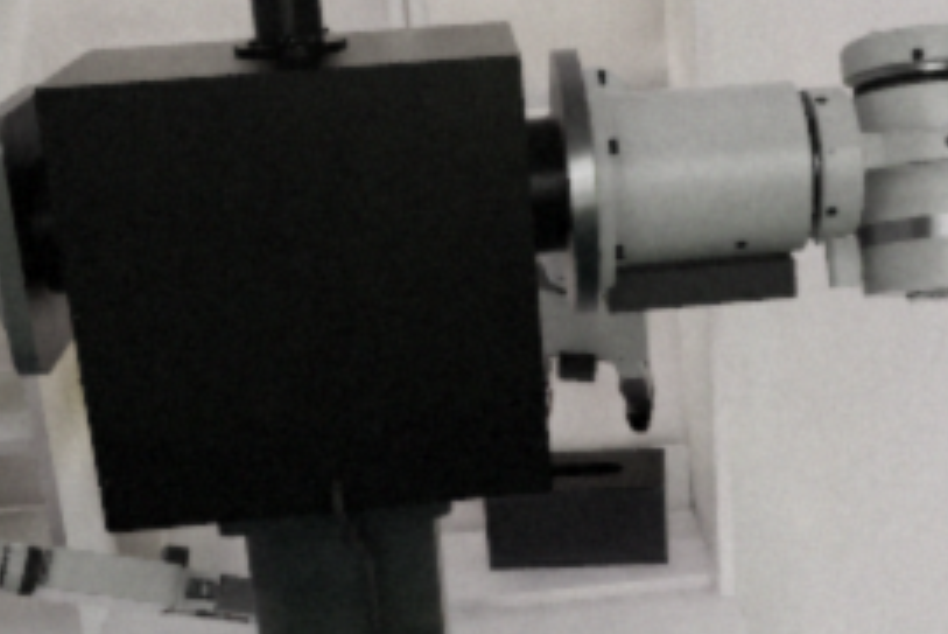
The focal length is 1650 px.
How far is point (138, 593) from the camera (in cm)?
155.8
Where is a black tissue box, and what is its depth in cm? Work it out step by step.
Location: (585, 495)
Opposite edges: (483, 512), (668, 505)
Span in pixels = √((668 − 483)² + (512 − 505)²) = 185 px
Physical span ≈ 21.1 cm
Distance = focal length × physical span / span in pixels = 1650 × 21.1 / 185 = 188.2 cm
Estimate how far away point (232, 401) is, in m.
1.020
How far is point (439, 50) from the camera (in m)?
1.009
